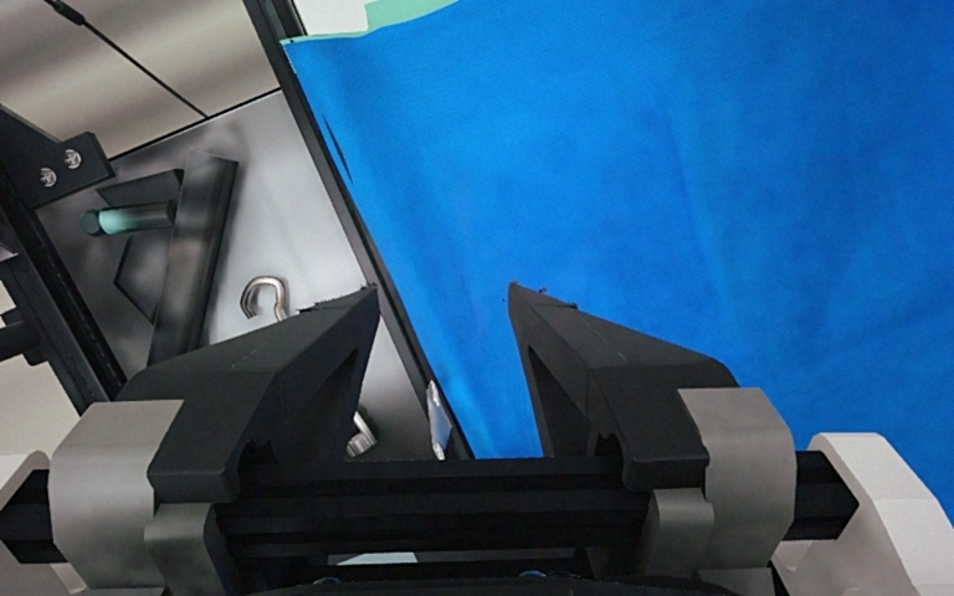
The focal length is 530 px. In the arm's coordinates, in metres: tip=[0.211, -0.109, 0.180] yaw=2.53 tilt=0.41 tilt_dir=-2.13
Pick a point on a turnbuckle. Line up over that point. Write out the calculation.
Turnbuckle: pixel (246, 311)
Spot straight below the gripper: (453, 260)
Offset right in the picture ≈ -0.111 m
Offset up in the picture ≈ -0.026 m
Picture right, in the arm's axes = (cos(yaw), sin(yaw)) = (cos(2.53), sin(2.53)) = (-0.819, 0.574)
Picture up, in the arm's axes = (-sin(yaw), cos(yaw)) = (-0.574, -0.819)
Move = offset right × picture right + offset up × picture up = -0.111 × (-0.819, 0.574) + (-0.026) × (-0.574, -0.819) = (0.106, -0.042) m
New position = tip + move = (0.211, -0.109) + (0.106, -0.042) = (0.317, -0.151) m
Length of the move = √(0.106² + (-0.042)²) = 0.114 m
Lined up to begin with (within 0.02 m)? 0.114 ≥ 0.02, so no
